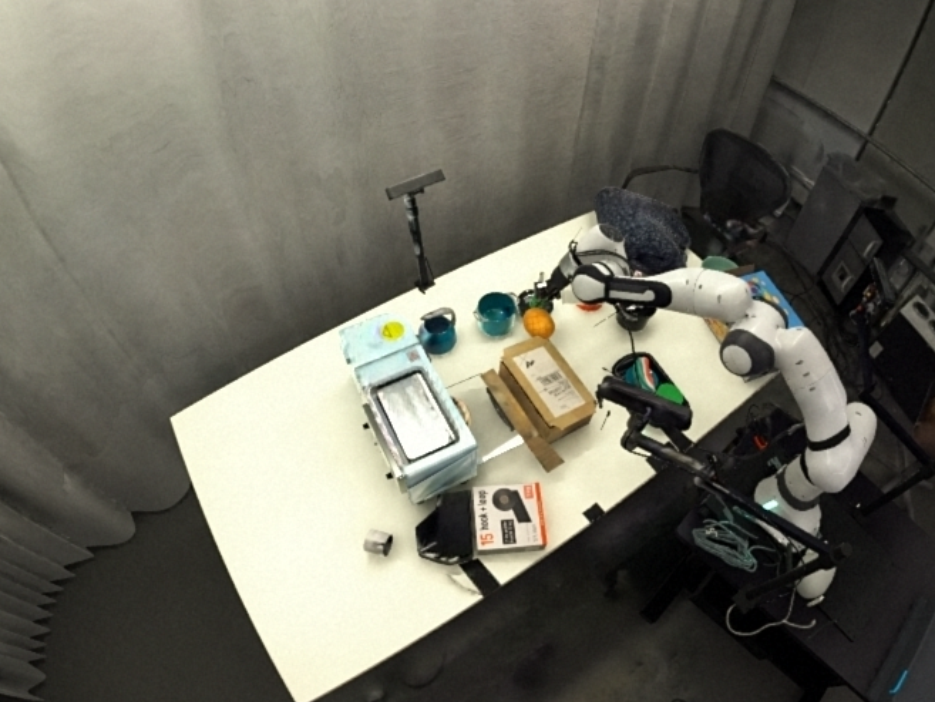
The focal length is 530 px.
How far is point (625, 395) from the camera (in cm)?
88.0
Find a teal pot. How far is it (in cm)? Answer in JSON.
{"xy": [500, 316], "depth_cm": 161.8}
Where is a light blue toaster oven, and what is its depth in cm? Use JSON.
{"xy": [416, 436], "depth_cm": 117.3}
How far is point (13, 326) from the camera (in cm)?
99.6
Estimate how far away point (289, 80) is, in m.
1.107
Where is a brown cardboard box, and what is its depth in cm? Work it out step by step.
Position in the image: (537, 372)
Opposite edges: (505, 347), (569, 434)
Span in pixels = sqrt((569 - 505)^2 + (434 - 347)^2) = 108 px
True span: about 28.5 cm
Depth = focal length * true span / span in pixels = 530 * 28.5 / 108 = 139.9 cm
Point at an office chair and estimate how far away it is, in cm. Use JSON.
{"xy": [753, 175], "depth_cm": 213.7}
